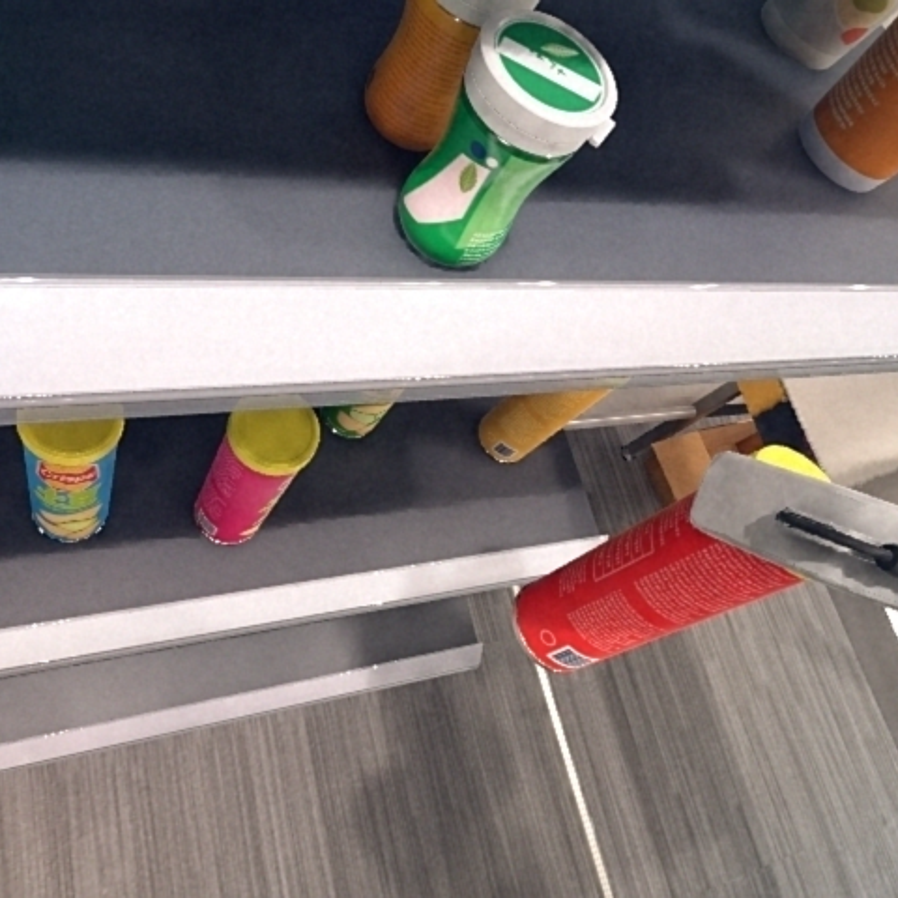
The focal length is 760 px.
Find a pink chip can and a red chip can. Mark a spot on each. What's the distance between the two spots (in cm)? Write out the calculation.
Pink chip can: pixel (244, 491), depth ≈ 62.5 cm
Red chip can: pixel (648, 593), depth ≈ 43.6 cm
Offset in the image plane ≈ 26.8 cm
Depth offset = 62.5 − 43.6 = 18.9 cm
Distance = √(offset in the image plane² + depth offset²) = √(26.8² + 18.9²) = 32.8 cm
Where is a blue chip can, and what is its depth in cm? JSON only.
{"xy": [62, 509], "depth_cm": 62.3}
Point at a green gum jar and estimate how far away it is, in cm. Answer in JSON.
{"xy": [464, 201], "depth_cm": 29.0}
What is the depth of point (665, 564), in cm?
42.3
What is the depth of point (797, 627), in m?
1.69
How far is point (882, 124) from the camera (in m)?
0.42
